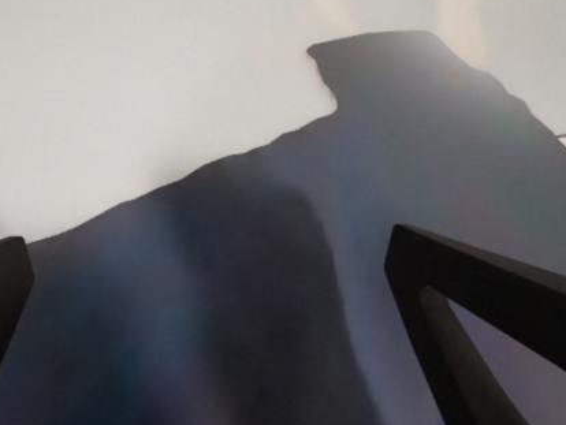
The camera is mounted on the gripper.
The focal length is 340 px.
Q: Order pixel (179, 313) and pixel (510, 193) by distance to the camera: which is closest?
A: pixel (179, 313)
Q: How far from the camera would you say pixel (331, 291) is, in cm? Digits only.
A: 11.4
Q: Could you estimate how far pixel (358, 12) is from the camera, in cm? Digits only.
A: 16.5
Q: What's the depth to pixel (328, 74), in cm? Digits only.
A: 14.8
Q: Work out which of pixel (350, 21) and pixel (3, 196) is closer to the camera.
A: pixel (3, 196)
Q: How far are pixel (328, 74) and pixel (350, 21) from each other, in cm? Digits only.
A: 3.9
